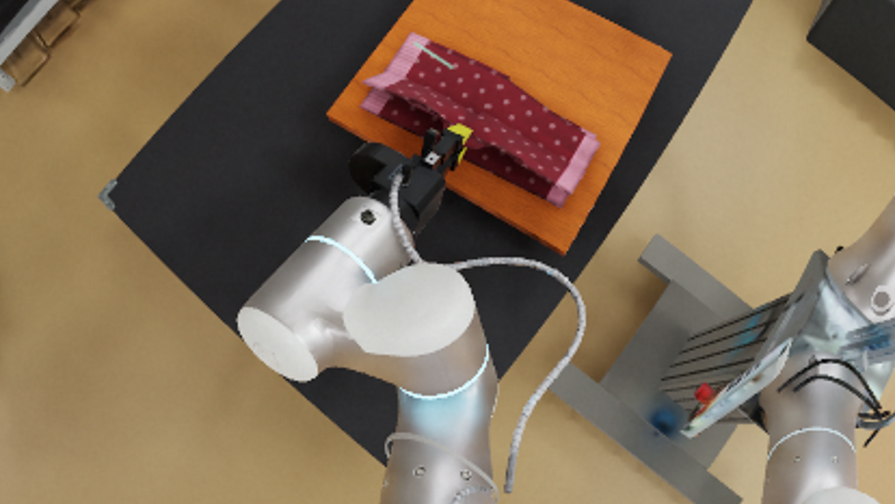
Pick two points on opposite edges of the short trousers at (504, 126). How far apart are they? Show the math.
Physical span ≈ 31.8 cm
Endpoints: (387, 68), (585, 167)
Span in pixels = √((585 - 387)² + (167 - 68)²) = 221 px
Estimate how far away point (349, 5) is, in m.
1.043
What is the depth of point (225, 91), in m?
1.027
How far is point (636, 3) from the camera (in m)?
0.953
